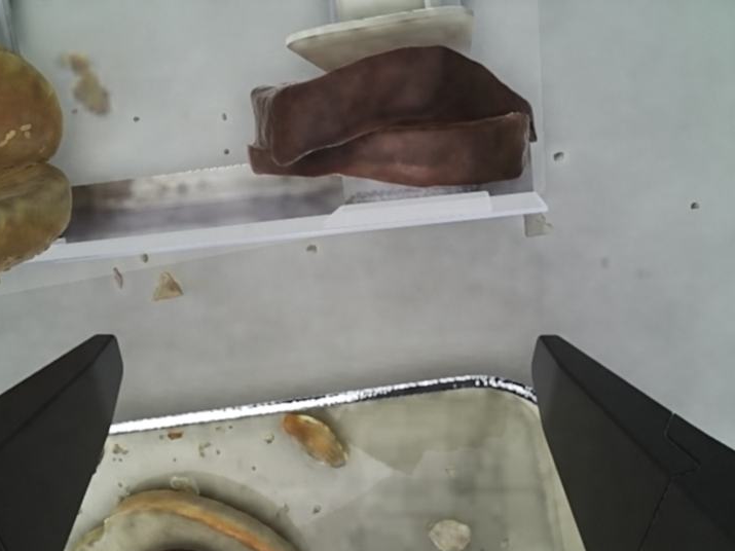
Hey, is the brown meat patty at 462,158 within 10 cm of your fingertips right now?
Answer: Yes.
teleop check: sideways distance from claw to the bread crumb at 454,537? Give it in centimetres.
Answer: Right: 3.9 cm.
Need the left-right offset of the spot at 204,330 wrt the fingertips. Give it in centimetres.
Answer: Left: 4.1 cm.
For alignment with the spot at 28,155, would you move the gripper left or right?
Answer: Left.
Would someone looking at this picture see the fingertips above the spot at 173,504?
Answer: Yes.
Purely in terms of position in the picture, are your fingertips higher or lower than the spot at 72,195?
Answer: Lower.
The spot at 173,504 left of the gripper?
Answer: Yes.
